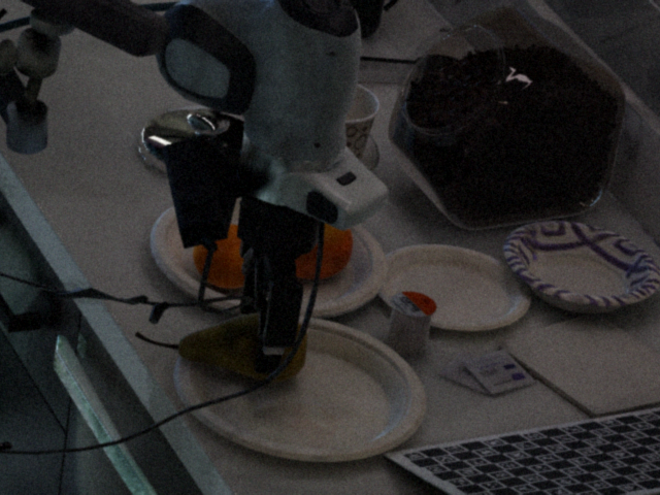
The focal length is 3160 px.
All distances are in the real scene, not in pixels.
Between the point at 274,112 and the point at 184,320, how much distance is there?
1.025ft

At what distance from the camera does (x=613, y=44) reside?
318.6 centimetres

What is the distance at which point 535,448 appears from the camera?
8.976 ft

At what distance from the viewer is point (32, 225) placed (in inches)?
119.12

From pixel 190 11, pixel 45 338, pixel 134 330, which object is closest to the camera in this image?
pixel 190 11

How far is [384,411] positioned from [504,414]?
112 millimetres

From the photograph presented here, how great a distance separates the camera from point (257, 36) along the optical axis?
2.619 m

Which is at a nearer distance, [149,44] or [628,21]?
[149,44]

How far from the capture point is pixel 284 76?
261.1 cm

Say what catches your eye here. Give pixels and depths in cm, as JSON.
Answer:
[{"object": "jar", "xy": [545, 147], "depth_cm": 305.3}, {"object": "small cup", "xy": [405, 315], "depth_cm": 284.8}, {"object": "napkin", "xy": [614, 385], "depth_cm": 287.1}]

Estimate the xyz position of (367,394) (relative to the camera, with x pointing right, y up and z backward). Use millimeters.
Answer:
(33, -131, -2808)

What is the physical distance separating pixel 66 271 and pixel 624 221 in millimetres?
575

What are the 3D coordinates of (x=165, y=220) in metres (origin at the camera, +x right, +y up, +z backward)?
(-0.155, 0.026, -2.974)

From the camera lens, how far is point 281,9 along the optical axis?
2.600 metres

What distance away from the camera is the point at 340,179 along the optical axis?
104.78 inches

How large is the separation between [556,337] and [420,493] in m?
0.300

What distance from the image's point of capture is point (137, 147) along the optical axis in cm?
313.2

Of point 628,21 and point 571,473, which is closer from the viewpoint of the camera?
point 571,473
